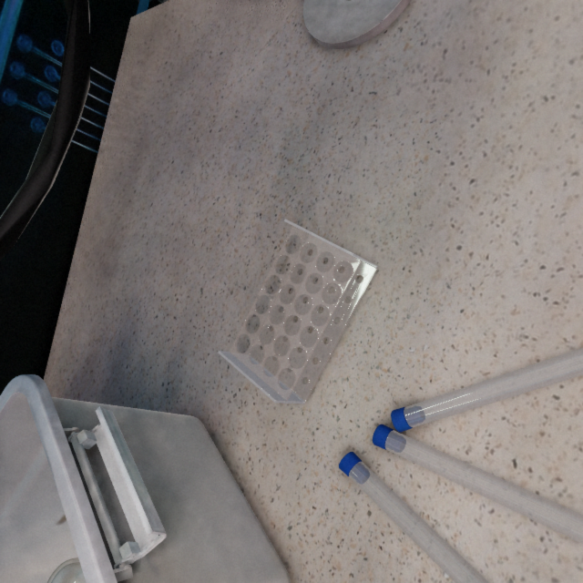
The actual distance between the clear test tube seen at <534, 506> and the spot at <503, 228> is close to 17.8 centimetres.
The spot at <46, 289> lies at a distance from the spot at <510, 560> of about 62.9 centimetres.
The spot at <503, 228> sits 33.6 centimetres from the camera.
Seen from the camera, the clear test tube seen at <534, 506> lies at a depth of 27.9 centimetres.
